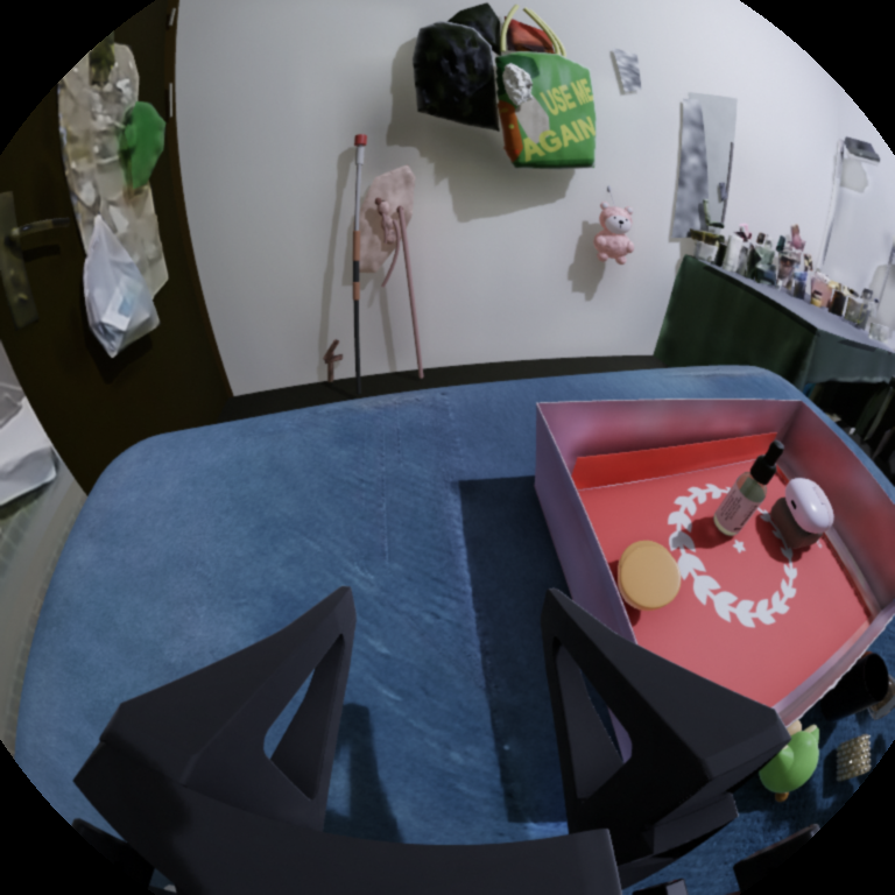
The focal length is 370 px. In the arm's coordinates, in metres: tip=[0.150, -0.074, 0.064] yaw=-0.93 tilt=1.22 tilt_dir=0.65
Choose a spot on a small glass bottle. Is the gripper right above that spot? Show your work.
Small glass bottle: pixel (745, 495)
Where the gripper would land: (449, 679)
Offset right in the picture ≈ 0.210 m
Offset up in the picture ≈ 0.084 m
Picture right, in the arm's axes = (cos(yaw), sin(yaw)) = (cos(-0.93), sin(-0.93)) = (0.598, -0.802)
Picture up, in the arm's axes = (-sin(yaw), cos(yaw)) = (0.802, 0.598)
Move = offset right × picture right + offset up × picture up = 0.210 × (0.598, -0.802) + 0.084 × (0.802, 0.598) = (0.193, -0.118) m
Goal = tip + move = (0.150, -0.074) + (0.193, -0.118) = (0.343, -0.192) m
Length of the move = √(0.193² + (-0.118)²) = 0.226 m
Lined up (within 0.02 m)? 0.226 ≥ 0.02, so no
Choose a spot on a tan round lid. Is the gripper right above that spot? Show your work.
Tan round lid: pixel (650, 584)
Where the gripper would land: (449, 679)
Offset right in the picture ≈ 0.113 m
Offset up in the picture ≈ 0.037 m
Picture right, in the arm's axes = (cos(yaw), sin(yaw)) = (cos(-0.93), sin(-0.93)) = (0.598, -0.802)
Picture up, in the arm's axes = (-sin(yaw), cos(yaw)) = (0.802, 0.598)
Move = offset right × picture right + offset up × picture up = 0.113 × (0.598, -0.802) + 0.037 × (0.802, 0.598) = (0.097, -0.069) m
Goal = tip + move = (0.150, -0.074) + (0.097, -0.069) = (0.247, -0.143) m
Length of the move = √(0.097² + (-0.069)²) = 0.119 m
Lined up (within 0.02 m)? 0.119 ≥ 0.02, so no
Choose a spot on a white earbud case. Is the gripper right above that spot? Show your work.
White earbud case: pixel (798, 500)
Where the gripper would land: (449, 679)
Offset right in the picture ≈ 0.279 m
Offset up in the picture ≈ 0.076 m
Picture right, in the arm's axes = (cos(yaw), sin(yaw)) = (cos(-0.93), sin(-0.93)) = (0.598, -0.802)
Picture up, in the arm's axes = (-sin(yaw), cos(yaw)) = (0.802, 0.598)
Move = offset right × picture right + offset up × picture up = 0.279 × (0.598, -0.802) + 0.076 × (0.802, 0.598) = (0.228, -0.178) m
Goal = tip + move = (0.150, -0.074) + (0.228, -0.178) = (0.378, -0.252) m
Length of the move = √(0.228² + (-0.178)²) = 0.289 m
Lined up (within 0.02 m)? 0.289 ≥ 0.02, so no
